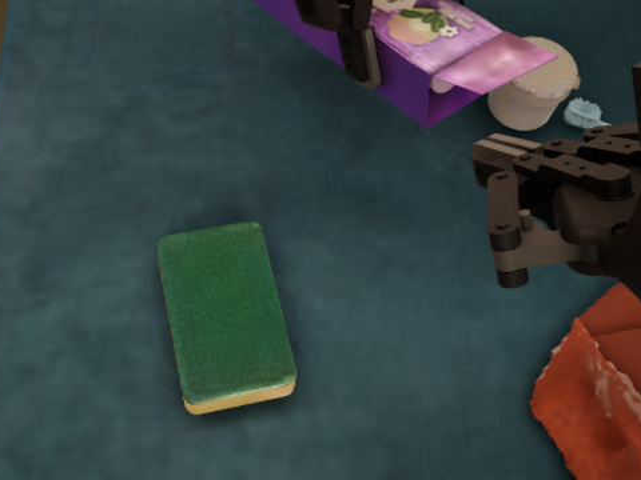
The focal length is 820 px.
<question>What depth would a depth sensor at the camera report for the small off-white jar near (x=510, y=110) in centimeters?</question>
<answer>Approximately 60.0 cm</answer>
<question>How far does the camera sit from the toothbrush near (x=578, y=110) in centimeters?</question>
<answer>Approximately 61.5 cm</answer>
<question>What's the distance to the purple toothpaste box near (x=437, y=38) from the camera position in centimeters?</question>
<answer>Approximately 46.5 cm</answer>
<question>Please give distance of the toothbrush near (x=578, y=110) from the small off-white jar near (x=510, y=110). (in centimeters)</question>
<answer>Approximately 5.6 cm</answer>
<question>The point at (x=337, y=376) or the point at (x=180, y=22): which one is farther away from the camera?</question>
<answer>The point at (x=180, y=22)</answer>
